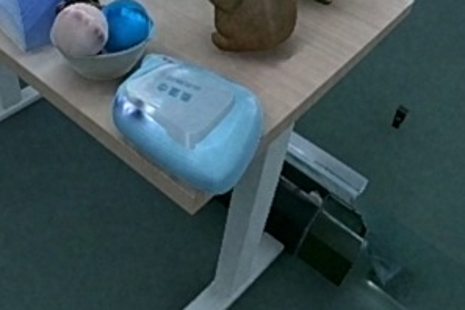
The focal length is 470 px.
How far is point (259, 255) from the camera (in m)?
1.255
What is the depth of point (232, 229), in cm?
97.4
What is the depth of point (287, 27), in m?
0.545
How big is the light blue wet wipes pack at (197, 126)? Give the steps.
Actual size ~ 14.8 cm
Edges: (119, 87), (253, 154)
Apparent size = sqrt((253 - 119)**2 + (154 - 87)**2) = 150 px
